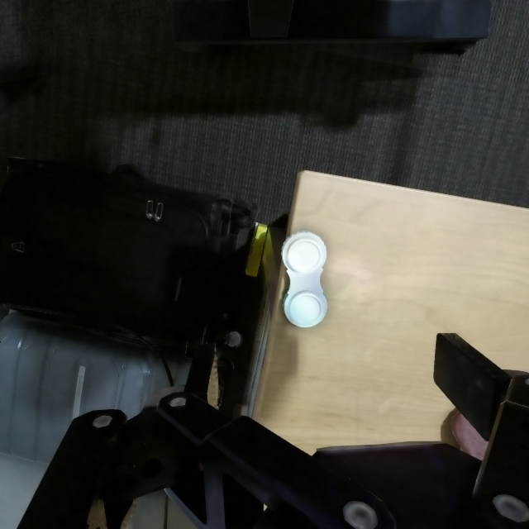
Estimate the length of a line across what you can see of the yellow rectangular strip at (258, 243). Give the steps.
Real size ≈ 13.7 cm
Edge pixels: (250, 275), (263, 224)
Apparent size = √((263 - 250)² + (275 - 224)²) = 53 px
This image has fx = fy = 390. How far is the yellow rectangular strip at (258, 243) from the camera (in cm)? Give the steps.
Depth = focal length × real size / apparent size = 390 × 13.7 / 53 = 100.8 cm
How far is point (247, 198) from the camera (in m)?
1.032
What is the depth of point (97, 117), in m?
0.987
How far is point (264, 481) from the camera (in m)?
0.074
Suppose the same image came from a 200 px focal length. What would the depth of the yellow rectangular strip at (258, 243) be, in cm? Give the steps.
Depth = focal length × real size / apparent size = 200 × 13.7 / 53 = 51.7 cm
